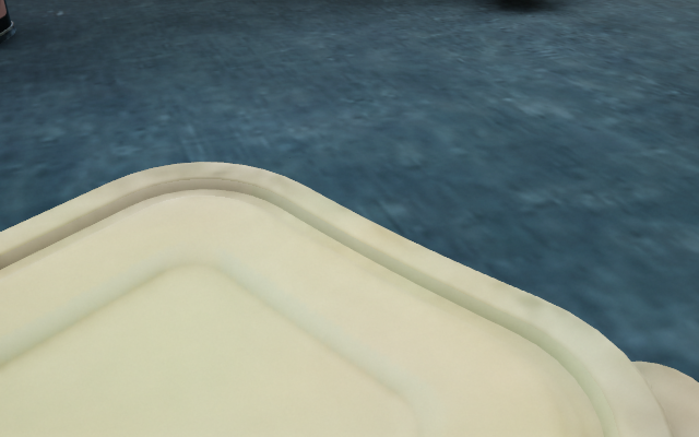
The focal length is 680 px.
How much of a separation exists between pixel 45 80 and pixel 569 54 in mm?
286

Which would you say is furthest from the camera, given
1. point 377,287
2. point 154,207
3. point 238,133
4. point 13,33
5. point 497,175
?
point 13,33

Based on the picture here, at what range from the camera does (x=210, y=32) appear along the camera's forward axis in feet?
1.35

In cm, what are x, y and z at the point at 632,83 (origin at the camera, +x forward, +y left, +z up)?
(35.8, -14.9, 7.1)

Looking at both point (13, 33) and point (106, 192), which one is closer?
point (106, 192)

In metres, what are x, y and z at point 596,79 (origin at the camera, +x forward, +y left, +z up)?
(0.362, -0.132, 0.074)

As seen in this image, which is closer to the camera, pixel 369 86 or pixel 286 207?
pixel 286 207

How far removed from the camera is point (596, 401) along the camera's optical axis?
10.9cm

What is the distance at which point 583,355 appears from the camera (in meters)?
0.12

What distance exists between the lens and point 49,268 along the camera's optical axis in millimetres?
133

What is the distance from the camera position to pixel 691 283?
21.9cm

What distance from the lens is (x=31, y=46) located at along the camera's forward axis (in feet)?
1.26

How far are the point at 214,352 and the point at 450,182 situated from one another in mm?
165

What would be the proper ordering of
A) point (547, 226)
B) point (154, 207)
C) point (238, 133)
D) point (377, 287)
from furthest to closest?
point (238, 133) → point (547, 226) → point (154, 207) → point (377, 287)

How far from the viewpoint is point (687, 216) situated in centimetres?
25.2

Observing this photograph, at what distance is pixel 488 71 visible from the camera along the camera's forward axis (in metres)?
0.37

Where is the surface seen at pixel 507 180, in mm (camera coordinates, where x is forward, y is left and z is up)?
(270, -63, 15)

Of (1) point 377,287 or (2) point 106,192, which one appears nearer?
(1) point 377,287

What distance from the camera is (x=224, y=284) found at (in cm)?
13.6

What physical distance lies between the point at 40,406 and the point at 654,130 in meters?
0.29

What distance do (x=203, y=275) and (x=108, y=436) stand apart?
0.04m

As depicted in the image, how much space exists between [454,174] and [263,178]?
126 mm

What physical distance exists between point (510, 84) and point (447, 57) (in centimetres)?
4.7
